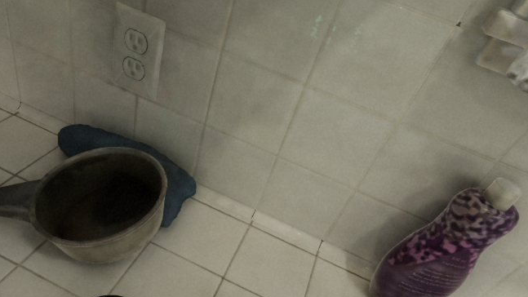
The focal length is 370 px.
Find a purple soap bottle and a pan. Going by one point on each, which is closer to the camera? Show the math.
Purple soap bottle: at (438, 247), depth ≈ 43.5 cm
Pan: at (86, 212), depth ≈ 51.1 cm
Depths: 43.5 < 51.1
Closer to the camera: purple soap bottle
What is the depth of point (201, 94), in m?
0.508
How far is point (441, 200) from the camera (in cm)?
46.8
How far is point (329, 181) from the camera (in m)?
0.512
